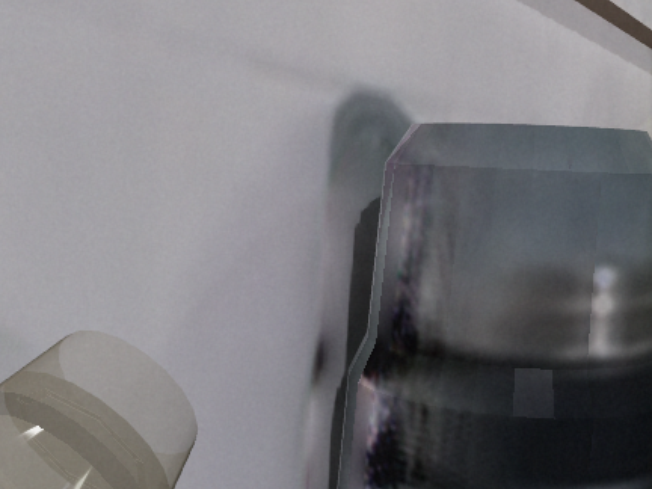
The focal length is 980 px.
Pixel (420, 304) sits 23.9 cm from the camera.
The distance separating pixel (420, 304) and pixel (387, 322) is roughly 1.3 cm.
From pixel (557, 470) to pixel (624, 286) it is 4.5 cm.
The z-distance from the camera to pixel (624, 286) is 23.5 cm.
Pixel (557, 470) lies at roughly 22.7 cm from the camera.
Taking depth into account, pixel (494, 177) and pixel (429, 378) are 4.9 cm apart.
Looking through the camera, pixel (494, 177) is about 22.9 cm away.
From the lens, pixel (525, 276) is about 22.9 cm away.
